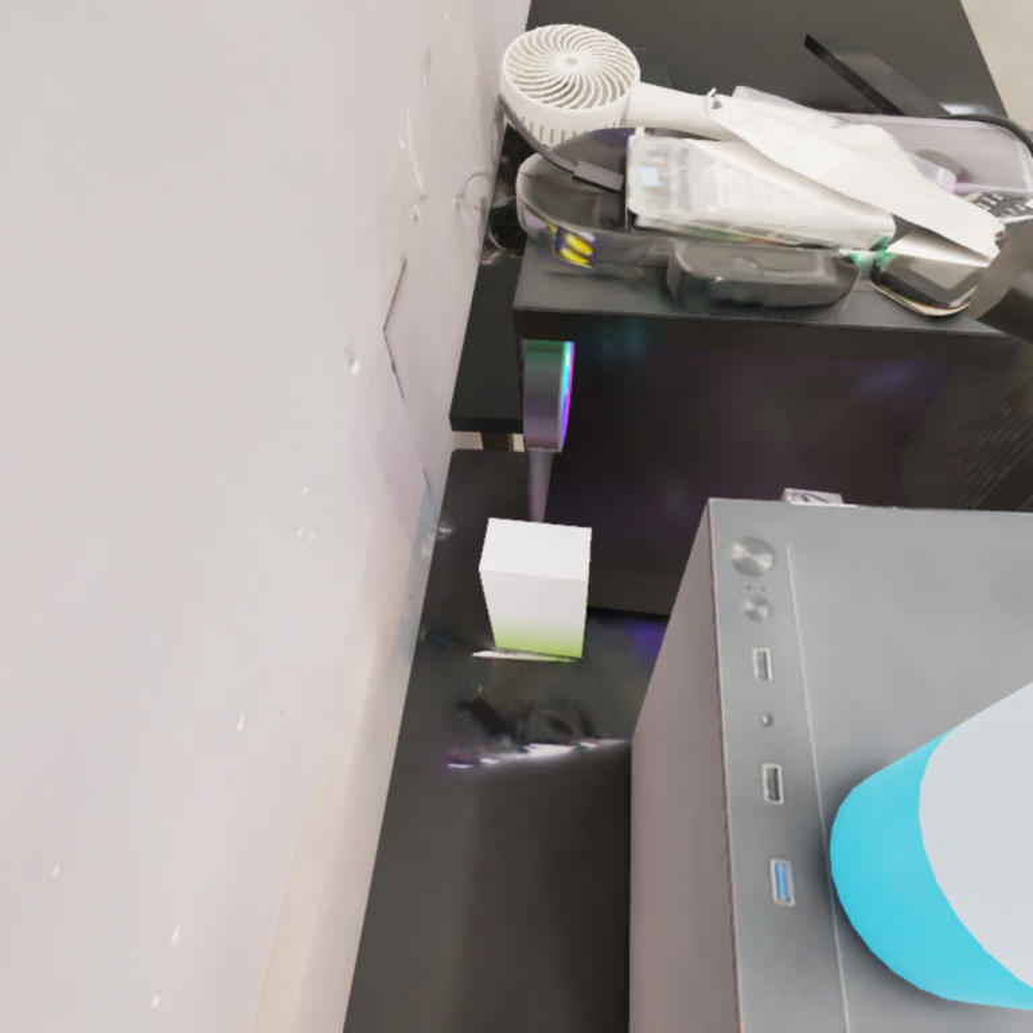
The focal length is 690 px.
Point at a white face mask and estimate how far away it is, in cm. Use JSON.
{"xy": [848, 163], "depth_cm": 42.2}
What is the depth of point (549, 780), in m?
0.70
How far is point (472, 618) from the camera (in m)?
0.80
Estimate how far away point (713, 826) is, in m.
0.28
